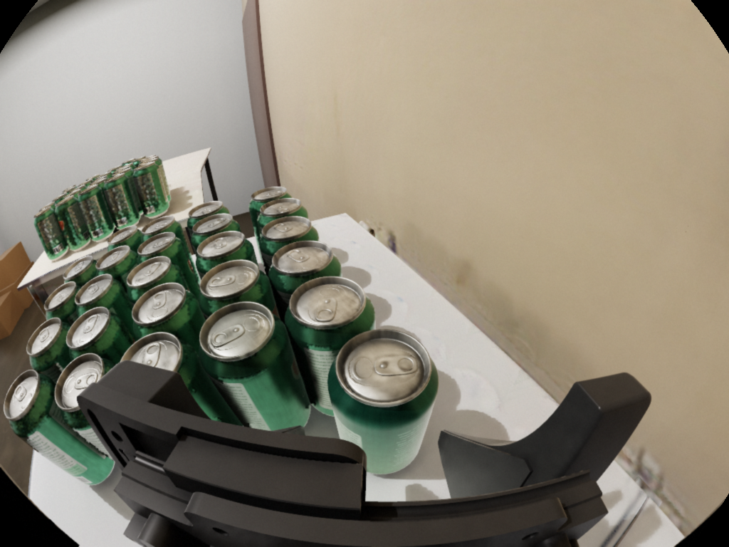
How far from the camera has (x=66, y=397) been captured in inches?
4.62

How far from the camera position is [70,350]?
6.14 inches

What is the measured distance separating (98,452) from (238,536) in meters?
0.294

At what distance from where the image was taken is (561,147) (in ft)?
0.727

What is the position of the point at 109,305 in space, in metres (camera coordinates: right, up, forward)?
(-0.258, -0.033, 0.218)

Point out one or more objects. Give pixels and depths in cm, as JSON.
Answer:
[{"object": "green can", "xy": [376, 407], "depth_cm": 13.9}]

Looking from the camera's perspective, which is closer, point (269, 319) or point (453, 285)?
point (269, 319)

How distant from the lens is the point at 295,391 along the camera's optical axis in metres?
0.203

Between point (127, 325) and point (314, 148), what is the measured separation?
2.799 feet

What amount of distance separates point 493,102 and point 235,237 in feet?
1.076

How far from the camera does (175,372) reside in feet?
0.163

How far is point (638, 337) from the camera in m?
0.188

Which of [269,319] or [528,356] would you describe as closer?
[269,319]

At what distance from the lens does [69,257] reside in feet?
1.385

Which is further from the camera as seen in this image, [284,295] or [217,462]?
[284,295]

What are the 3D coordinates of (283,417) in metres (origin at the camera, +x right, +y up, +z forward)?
(-0.062, -0.110, 0.200)

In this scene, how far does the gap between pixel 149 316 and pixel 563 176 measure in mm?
394

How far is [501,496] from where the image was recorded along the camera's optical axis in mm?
32
